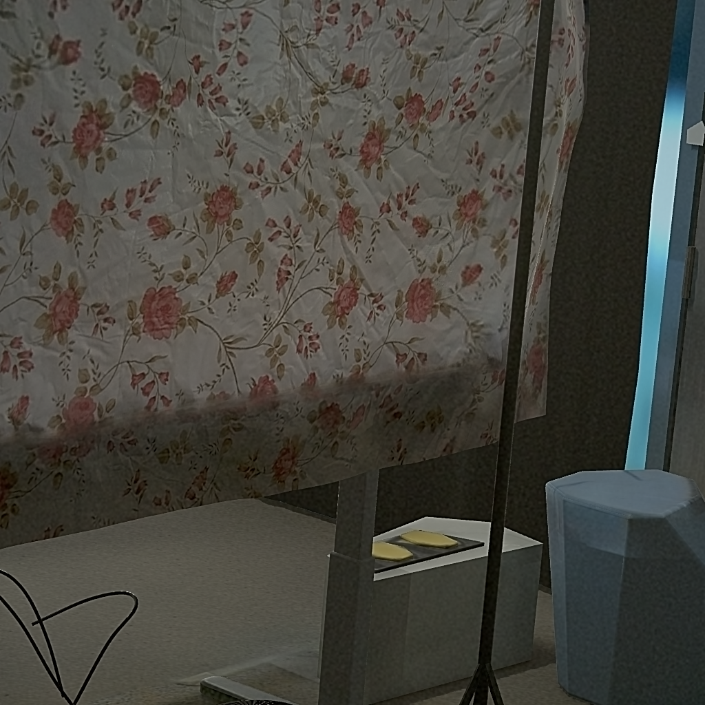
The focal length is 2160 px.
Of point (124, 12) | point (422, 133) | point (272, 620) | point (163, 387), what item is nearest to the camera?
point (124, 12)

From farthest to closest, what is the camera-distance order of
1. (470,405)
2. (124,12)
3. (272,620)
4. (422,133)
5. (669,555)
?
1. (272,620)
2. (669,555)
3. (470,405)
4. (422,133)
5. (124,12)

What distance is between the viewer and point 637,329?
5.06 metres

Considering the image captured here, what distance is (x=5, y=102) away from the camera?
2819mm

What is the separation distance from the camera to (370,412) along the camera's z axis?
355.6 cm

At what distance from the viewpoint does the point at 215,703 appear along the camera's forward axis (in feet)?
14.48

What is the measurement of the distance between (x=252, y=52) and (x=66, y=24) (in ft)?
1.18

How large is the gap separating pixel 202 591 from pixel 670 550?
1.24 metres

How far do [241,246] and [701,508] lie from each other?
1673 millimetres

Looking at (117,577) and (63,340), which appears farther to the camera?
(117,577)

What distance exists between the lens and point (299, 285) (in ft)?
10.98

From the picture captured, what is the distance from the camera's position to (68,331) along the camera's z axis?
3.00 meters

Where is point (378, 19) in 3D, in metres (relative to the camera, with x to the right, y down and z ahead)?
(0.040, -0.514, 3.333)

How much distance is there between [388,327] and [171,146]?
631mm

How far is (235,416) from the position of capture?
331.2 centimetres

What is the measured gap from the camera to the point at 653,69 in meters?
4.95

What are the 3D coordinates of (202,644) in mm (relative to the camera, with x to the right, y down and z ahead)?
(-332, 643, 4757)

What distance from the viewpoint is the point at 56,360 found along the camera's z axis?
9.818 ft

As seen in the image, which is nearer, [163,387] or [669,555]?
[163,387]

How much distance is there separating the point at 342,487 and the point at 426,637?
56.5cm

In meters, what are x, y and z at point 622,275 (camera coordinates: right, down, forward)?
(0.635, -0.180, 5.066)

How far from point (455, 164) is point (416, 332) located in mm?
287

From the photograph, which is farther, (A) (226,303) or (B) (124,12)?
(A) (226,303)
